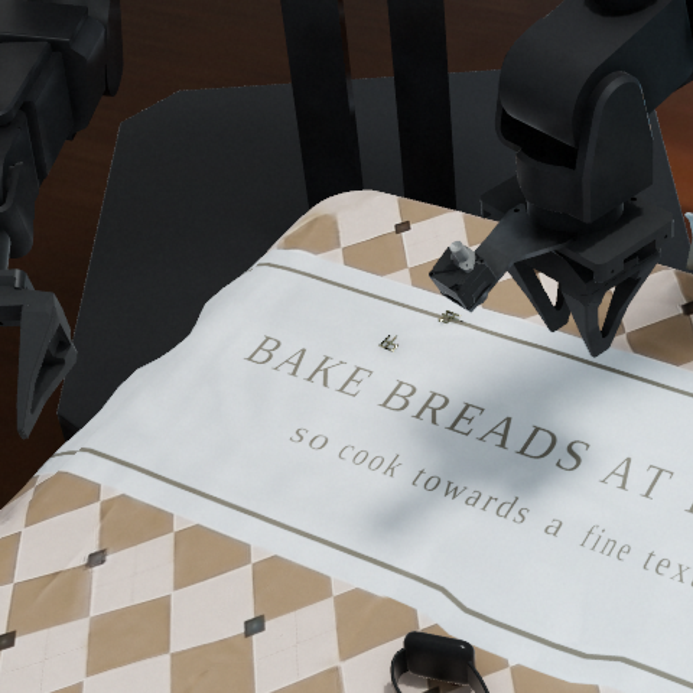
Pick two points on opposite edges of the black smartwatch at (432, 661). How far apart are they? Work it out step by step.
Physical size ~ 4.8 cm
Endpoints: (391, 661), (476, 661)
Size in the image = 476 - 391 = 85 px
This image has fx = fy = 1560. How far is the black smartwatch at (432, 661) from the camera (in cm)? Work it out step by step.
Distance from the camera = focal length * physical size / size in the image = 1560 * 4.8 / 85 = 88.1 cm
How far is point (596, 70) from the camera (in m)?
0.829
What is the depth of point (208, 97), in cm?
180.8
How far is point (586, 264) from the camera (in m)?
0.881
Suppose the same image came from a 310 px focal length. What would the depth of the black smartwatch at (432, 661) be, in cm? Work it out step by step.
Distance from the camera = focal length * physical size / size in the image = 310 * 4.8 / 85 = 17.5 cm
